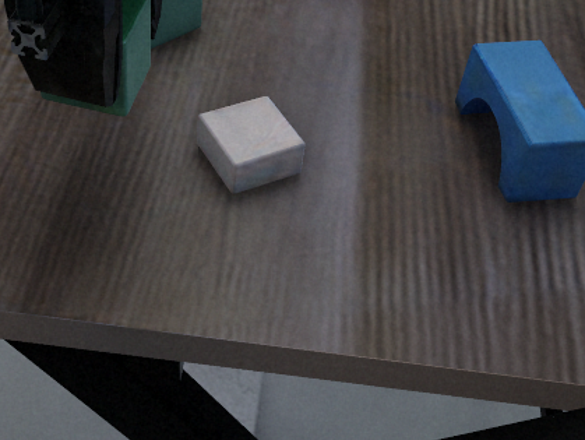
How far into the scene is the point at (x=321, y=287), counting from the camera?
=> The point at (x=321, y=287) lies at roughly 29.8 centimetres from the camera.
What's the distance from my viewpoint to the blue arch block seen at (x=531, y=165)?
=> The estimated depth of the blue arch block seen at (x=531, y=165) from the camera is 32.1 centimetres.
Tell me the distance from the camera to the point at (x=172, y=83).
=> The distance from the camera to the point at (x=172, y=83) is 36.3 centimetres.
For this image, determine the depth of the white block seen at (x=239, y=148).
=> Seen from the camera, the white block seen at (x=239, y=148) lies at a depth of 31.7 centimetres.
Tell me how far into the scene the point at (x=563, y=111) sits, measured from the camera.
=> Along the camera's viewing axis, the point at (x=563, y=111) is 32.7 centimetres out.
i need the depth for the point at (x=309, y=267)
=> Judging by eye, the point at (x=309, y=267) is 30.3 centimetres from the camera.
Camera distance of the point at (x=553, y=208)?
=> The point at (x=553, y=208) has a depth from the camera of 33.5 centimetres.
